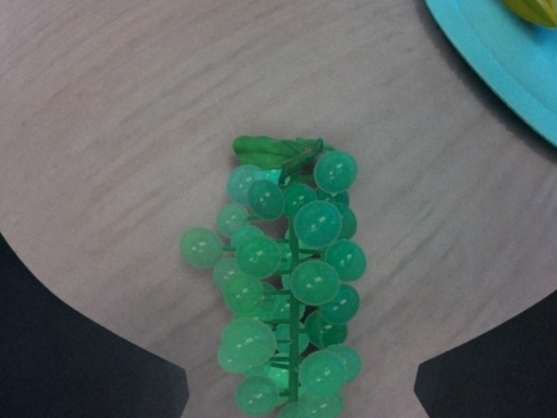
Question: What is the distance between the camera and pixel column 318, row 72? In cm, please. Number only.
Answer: 17.2

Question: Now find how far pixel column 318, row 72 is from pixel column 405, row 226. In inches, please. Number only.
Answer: 4.0

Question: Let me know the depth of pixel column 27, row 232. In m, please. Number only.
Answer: 0.145

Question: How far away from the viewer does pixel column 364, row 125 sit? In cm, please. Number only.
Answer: 16.3

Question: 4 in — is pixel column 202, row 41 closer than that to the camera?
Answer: no

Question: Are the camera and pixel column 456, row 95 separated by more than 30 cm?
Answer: no

